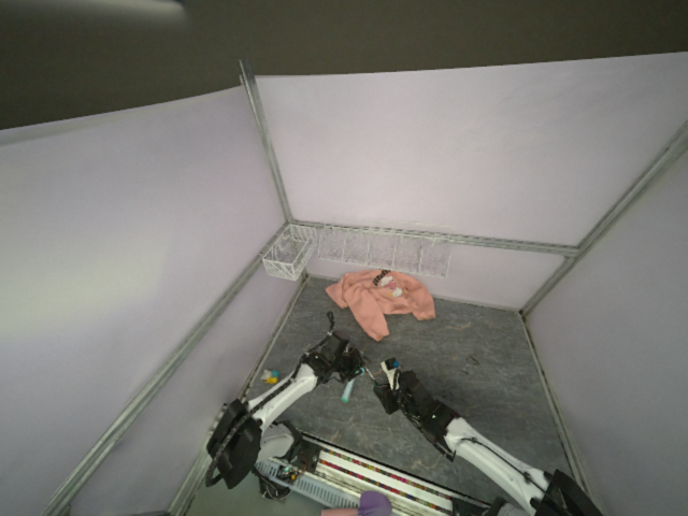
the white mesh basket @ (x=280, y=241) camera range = 99 cm.
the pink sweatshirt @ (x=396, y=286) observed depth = 109 cm.
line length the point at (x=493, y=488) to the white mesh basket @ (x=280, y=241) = 113 cm.
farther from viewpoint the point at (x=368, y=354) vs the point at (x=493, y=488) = The point at (x=368, y=354).
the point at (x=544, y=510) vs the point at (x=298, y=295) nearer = The point at (x=544, y=510).
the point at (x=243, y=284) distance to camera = 80 cm.
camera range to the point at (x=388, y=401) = 65 cm.
